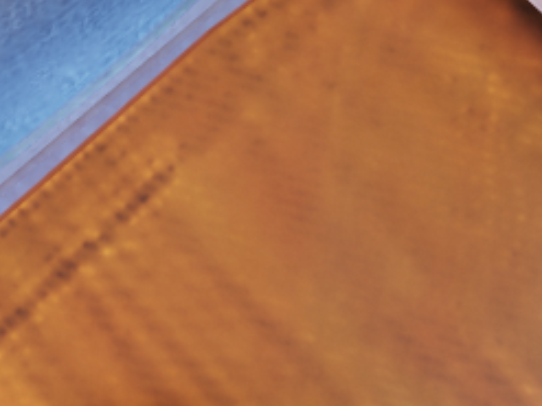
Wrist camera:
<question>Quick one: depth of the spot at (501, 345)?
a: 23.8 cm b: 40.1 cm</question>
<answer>a</answer>
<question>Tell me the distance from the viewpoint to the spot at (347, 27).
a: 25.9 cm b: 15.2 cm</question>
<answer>a</answer>
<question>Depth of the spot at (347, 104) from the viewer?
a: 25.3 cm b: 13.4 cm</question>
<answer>a</answer>
